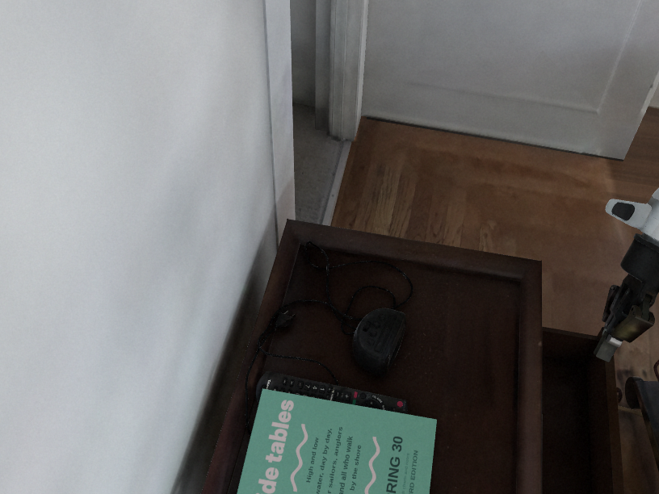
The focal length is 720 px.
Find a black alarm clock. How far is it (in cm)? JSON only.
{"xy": [371, 351], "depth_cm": 103.7}
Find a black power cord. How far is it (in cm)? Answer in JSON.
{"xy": [284, 322], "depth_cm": 108.6}
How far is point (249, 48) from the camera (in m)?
0.930
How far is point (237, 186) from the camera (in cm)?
99.1
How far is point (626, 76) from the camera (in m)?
2.098
